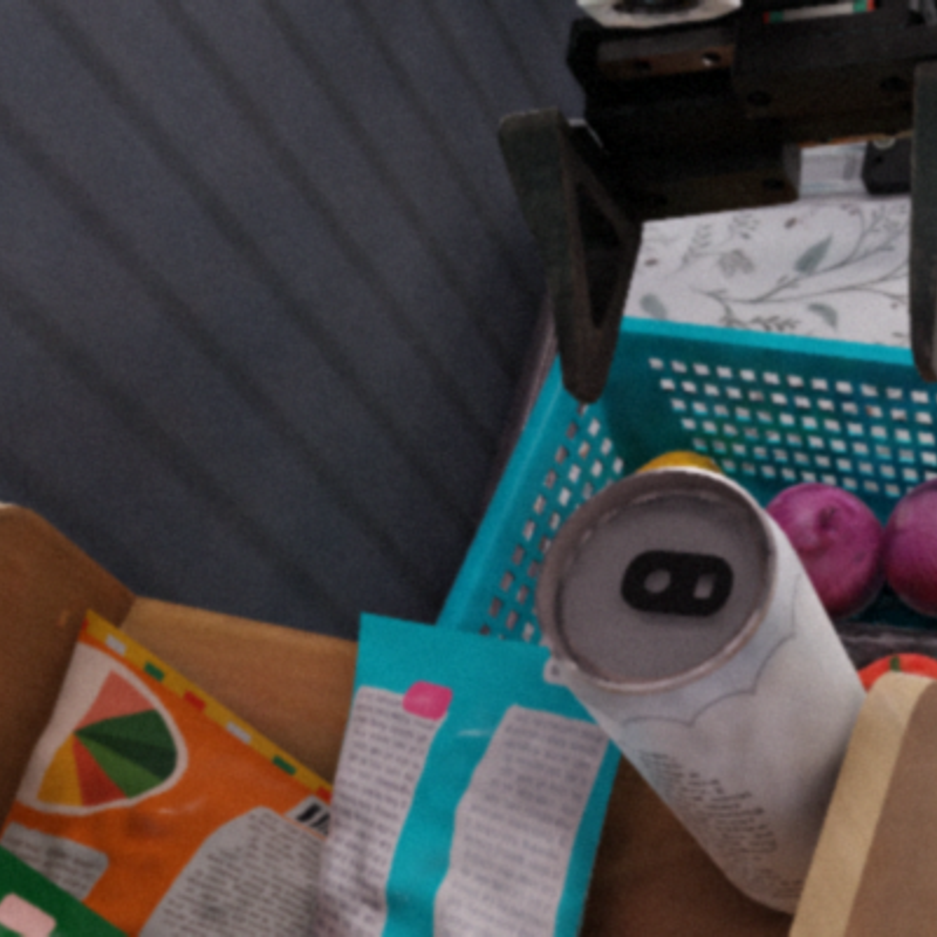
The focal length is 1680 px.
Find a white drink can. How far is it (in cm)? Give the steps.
Location: (654, 570)
Edge pixels: (628, 758), (817, 599)
Apparent size = sqrt((817 - 628)**2 + (758 - 599)**2) = 247 px
Actual size ~ 5.5 cm
Distance from the camera = focal length * actual size / apparent size = 1680 * 5.5 / 247 = 37.4 cm
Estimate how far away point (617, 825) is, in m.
0.491
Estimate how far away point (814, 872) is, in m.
0.382
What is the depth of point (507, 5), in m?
1.075
